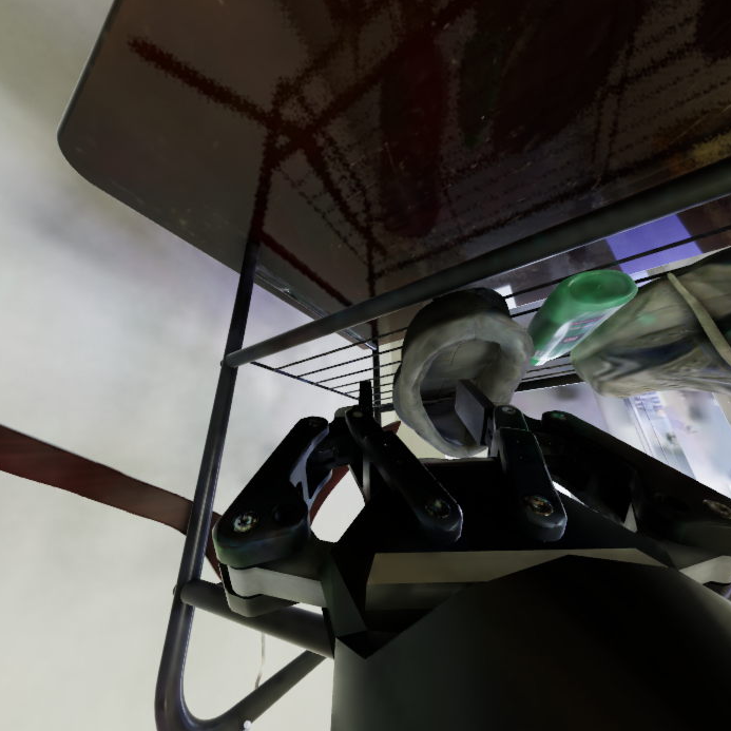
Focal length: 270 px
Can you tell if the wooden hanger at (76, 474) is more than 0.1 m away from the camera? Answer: Yes
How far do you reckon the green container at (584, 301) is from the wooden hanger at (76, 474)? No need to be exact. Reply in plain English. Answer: The green container at (584, 301) and the wooden hanger at (76, 474) sit about 33 cm from each other.
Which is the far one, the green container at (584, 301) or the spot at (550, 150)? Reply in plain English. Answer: Of the green container at (584, 301) and the spot at (550, 150), the more remote from the camera is the spot at (550, 150).
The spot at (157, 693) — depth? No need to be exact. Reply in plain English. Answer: The spot at (157, 693) appears at a camera distance of 18 cm.
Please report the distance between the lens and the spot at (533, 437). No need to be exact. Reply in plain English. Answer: From the lens, the spot at (533, 437) is about 10 cm away.
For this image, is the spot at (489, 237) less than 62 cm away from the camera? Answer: Yes
